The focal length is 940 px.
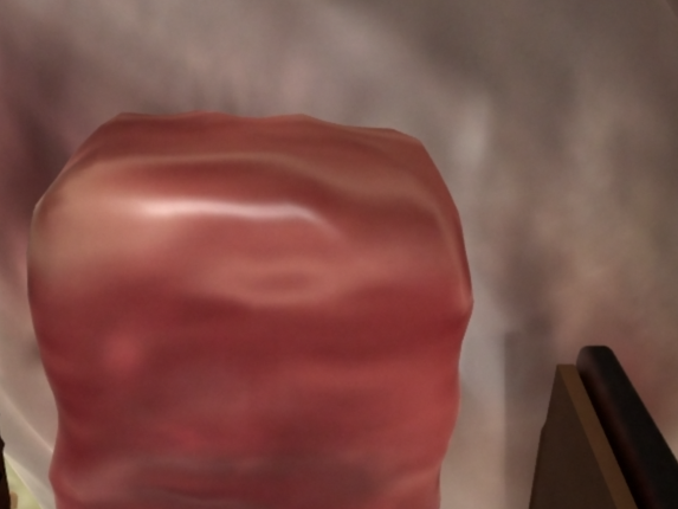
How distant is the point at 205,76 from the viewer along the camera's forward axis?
153mm

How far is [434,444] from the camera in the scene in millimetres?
117

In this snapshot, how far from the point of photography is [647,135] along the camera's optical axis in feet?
0.49

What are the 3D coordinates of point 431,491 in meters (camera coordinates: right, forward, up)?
(0.012, 0.124, -0.030)

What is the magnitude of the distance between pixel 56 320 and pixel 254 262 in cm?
2.4

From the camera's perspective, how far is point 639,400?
0.349ft

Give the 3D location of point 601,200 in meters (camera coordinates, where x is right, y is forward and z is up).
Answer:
(0.039, 0.145, 0.008)

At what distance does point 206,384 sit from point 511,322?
0.05 meters

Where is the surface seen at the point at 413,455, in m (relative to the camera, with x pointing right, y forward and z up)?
(0.009, 0.117, -0.024)

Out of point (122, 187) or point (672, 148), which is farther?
point (672, 148)

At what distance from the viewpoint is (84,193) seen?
9.8 centimetres

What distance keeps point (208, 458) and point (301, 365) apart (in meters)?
0.02

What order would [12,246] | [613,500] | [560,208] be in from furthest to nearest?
[12,246], [560,208], [613,500]

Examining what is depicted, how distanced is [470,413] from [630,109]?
5.2 cm

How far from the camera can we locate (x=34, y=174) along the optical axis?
7.46 inches

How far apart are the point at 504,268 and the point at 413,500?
3.8 cm

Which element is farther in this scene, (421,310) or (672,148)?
(672,148)

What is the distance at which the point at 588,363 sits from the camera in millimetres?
112

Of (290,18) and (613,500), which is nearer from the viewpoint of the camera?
(613,500)

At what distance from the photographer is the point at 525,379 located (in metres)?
0.14

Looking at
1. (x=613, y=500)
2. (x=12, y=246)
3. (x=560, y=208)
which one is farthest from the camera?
(x=12, y=246)

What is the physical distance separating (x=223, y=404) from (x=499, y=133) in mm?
60

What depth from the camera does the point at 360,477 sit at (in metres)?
0.12
